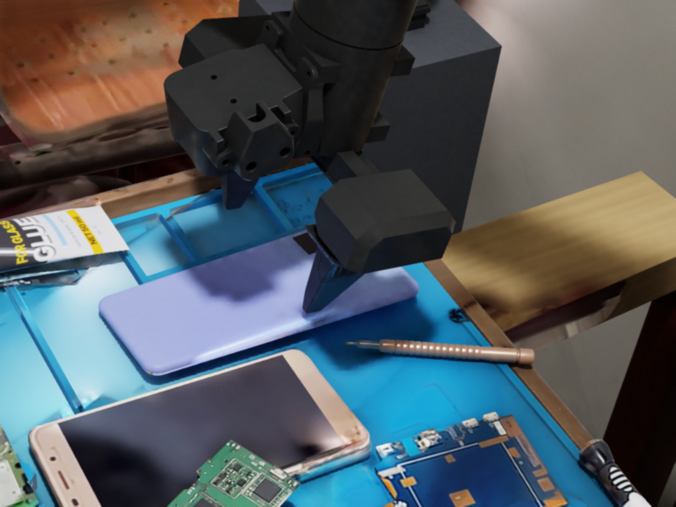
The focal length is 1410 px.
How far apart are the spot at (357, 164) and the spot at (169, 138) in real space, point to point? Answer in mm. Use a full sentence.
The segment joining the spot at (357, 164) and the spot at (169, 138) has a length of 742 millimetres.
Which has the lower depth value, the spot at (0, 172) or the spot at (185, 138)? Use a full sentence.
Looking at the spot at (0, 172) and the spot at (185, 138), what sits nearer the lens is the spot at (185, 138).
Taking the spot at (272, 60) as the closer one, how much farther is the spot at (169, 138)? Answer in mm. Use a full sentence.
The spot at (169, 138) sits deeper in the scene than the spot at (272, 60), by 732 millimetres.
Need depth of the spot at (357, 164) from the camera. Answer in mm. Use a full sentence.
Seen from the camera, the spot at (357, 164) lies at a depth of 707 millimetres.
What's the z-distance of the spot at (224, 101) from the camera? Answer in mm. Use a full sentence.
From the lens, the spot at (224, 101) is about 673 millimetres away.
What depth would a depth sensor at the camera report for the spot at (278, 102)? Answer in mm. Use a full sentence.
The spot at (278, 102) has a depth from the camera of 672 millimetres.
